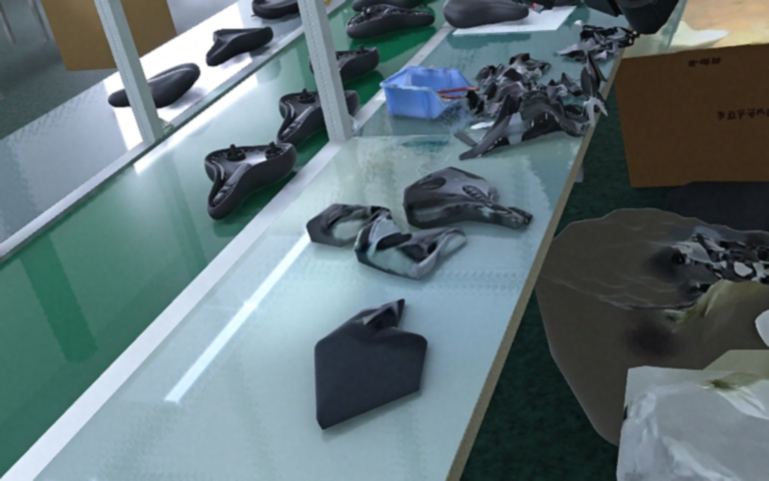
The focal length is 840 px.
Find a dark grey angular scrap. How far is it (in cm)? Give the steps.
Pixel: (395, 363)
Opposite edges: (314, 381), (423, 336)
Size in pixels = √((423 − 314)² + (381 − 336)²) = 118 px
Physical size ≈ 15.7 cm
Depth = focal length × physical size ÷ size in pixels = 840 × 15.7 ÷ 118 = 111.8 cm
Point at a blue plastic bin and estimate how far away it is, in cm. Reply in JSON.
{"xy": [409, 101], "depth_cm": 183.4}
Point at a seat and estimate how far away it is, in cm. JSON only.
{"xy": [253, 172], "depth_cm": 163.4}
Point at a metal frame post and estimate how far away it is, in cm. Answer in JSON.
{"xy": [335, 92], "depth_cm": 175.1}
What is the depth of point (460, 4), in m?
2.366
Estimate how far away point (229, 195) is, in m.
1.583
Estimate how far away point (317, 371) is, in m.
1.057
